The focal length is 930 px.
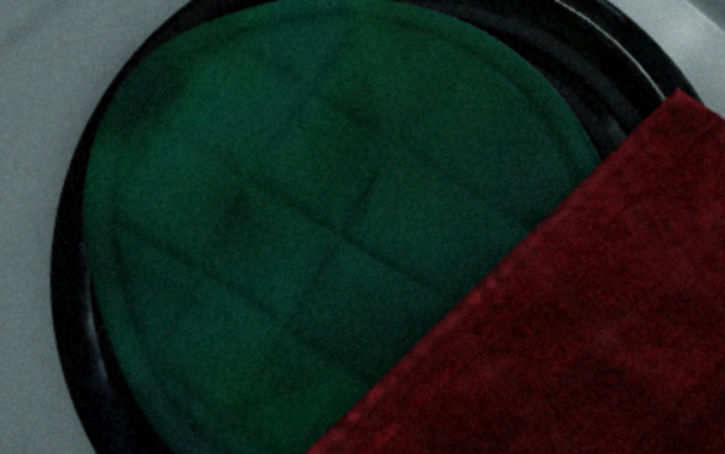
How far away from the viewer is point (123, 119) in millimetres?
322

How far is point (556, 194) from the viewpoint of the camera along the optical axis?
12.35 inches

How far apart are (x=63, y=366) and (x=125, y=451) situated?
0.037 m

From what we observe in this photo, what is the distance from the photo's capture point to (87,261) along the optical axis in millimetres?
326

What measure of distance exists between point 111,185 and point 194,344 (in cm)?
6.3

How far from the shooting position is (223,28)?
0.327m

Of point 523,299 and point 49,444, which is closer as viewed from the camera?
point 523,299

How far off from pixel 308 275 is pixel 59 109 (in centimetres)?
11.7

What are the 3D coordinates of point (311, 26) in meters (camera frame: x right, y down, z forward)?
(-0.018, -0.070, 0.322)

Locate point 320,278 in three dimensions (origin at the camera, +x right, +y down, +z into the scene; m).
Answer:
(-0.014, 0.017, 0.305)

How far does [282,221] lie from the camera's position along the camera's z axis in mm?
311

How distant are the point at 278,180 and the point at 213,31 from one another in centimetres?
6.1

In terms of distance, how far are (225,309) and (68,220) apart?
7.1 cm

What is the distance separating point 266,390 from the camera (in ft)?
0.996

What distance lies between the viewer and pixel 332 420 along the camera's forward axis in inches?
12.02

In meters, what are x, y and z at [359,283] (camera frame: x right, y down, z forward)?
(-0.001, 0.018, 0.303)

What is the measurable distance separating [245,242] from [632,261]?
12.6 cm

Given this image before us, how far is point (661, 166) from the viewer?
30.6cm

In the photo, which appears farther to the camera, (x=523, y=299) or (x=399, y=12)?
(x=399, y=12)

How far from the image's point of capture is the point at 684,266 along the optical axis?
308mm
